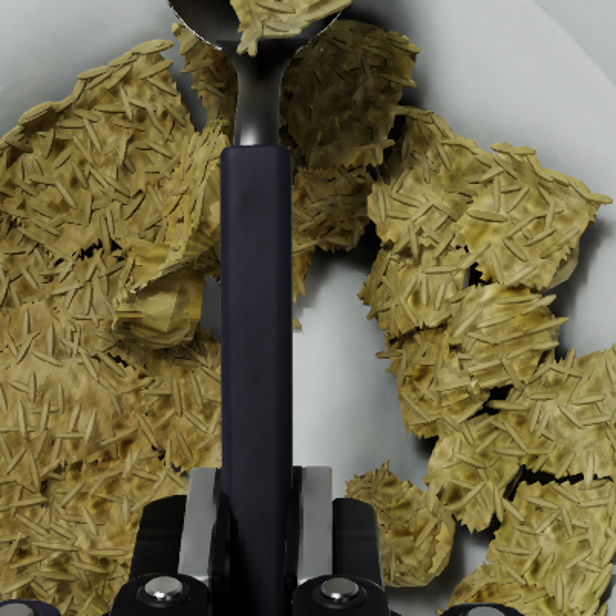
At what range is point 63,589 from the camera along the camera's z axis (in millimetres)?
260

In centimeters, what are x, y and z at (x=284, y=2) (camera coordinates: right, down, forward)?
(-0.4, -5.0, 22.2)

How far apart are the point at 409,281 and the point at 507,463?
0.041 meters

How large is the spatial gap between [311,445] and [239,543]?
0.083 meters

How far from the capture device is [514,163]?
0.261m

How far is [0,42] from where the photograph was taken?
26.2 centimetres

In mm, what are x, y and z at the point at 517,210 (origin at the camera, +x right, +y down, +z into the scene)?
(41, -19, 260)

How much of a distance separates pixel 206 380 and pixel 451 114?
0.073 m

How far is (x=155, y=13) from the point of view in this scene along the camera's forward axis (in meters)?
0.267

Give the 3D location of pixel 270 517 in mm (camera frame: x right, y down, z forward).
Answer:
(-6, 31, 196)

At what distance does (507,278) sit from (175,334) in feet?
0.214

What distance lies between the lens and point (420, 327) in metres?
0.261

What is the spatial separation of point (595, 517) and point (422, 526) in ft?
0.111

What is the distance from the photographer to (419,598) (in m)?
0.270

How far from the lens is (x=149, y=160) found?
26.8 centimetres

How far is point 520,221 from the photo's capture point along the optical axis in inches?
10.16

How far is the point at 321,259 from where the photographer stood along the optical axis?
0.285m
